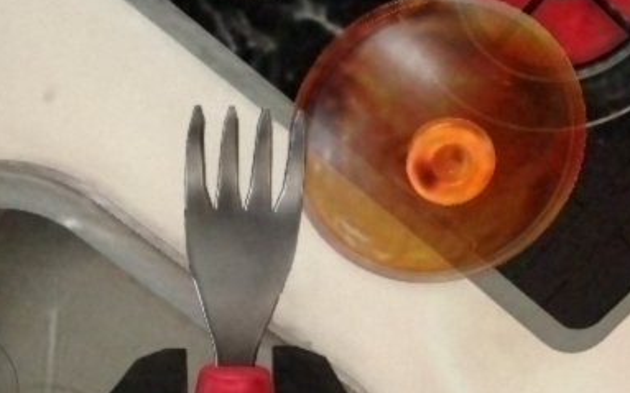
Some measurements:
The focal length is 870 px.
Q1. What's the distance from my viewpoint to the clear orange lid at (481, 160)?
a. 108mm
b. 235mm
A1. b

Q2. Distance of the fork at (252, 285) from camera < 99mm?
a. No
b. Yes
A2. a

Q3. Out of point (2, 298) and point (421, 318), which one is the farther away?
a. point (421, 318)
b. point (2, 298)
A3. b

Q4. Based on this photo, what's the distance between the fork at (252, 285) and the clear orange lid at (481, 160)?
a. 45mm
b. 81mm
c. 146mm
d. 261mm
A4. b

